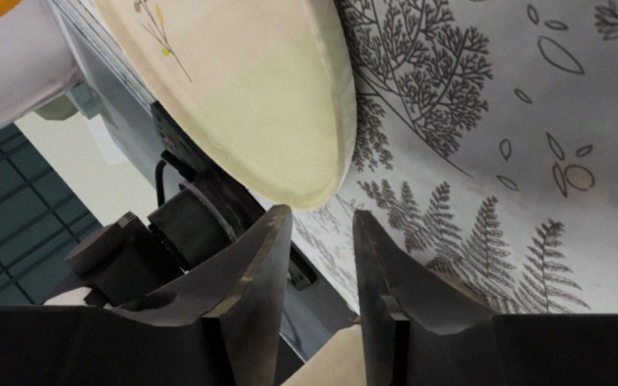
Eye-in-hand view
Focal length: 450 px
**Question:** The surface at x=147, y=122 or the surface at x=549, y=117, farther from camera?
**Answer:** surface at x=147, y=122

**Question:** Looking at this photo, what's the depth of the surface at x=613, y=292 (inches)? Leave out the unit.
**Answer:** 4.8

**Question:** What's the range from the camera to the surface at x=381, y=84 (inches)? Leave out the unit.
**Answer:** 5.6

